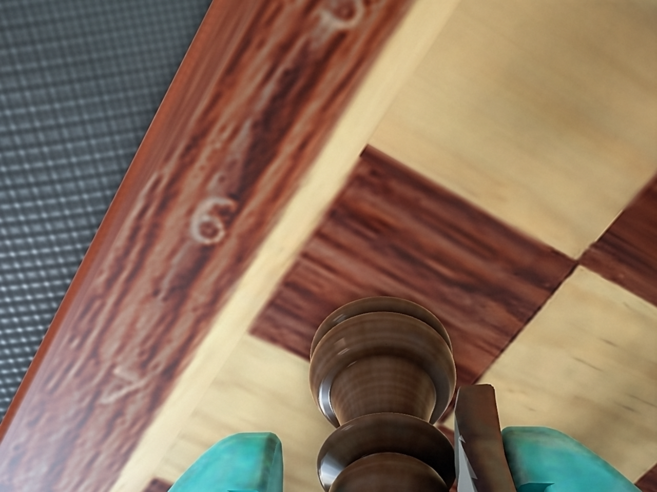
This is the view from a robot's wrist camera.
Input: Say the depth of the dark brown pawn located at (381, 394).
Output: 2.8 inches from the camera.
Input: Say the depth of the point at (619, 80).
Output: Close to 3.3 inches.
Input: Estimate the distance between the camera and the point at (472, 116).
Output: It's 3.4 inches away.
